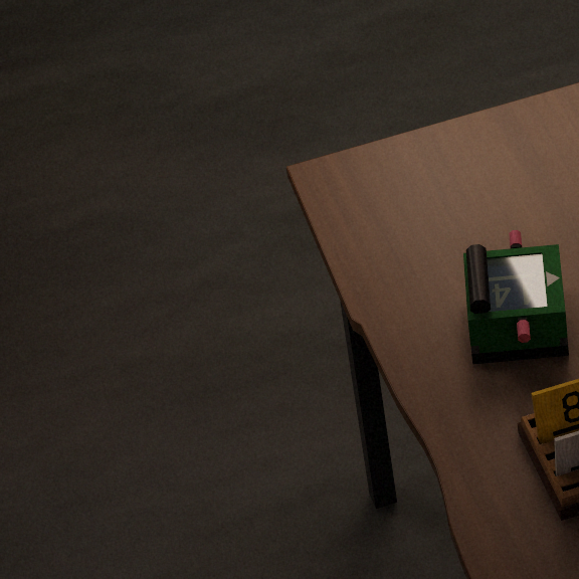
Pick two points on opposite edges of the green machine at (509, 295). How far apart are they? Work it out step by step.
Real size ≈ 14.5 cm
Edges: (466, 299), (562, 291)
Apparent size = sqrt((562 - 466)^2 + (299 - 291)^2) = 96 px
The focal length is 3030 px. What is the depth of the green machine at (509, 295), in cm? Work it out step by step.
Depth = focal length * real size / apparent size = 3030 * 14.5 / 96 = 457.7 cm
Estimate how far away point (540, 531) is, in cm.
427.0
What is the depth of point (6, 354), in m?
5.673
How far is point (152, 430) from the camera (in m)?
5.504
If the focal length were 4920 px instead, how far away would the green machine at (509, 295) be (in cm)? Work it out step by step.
Depth = focal length * real size / apparent size = 4920 * 14.5 / 96 = 743.1 cm
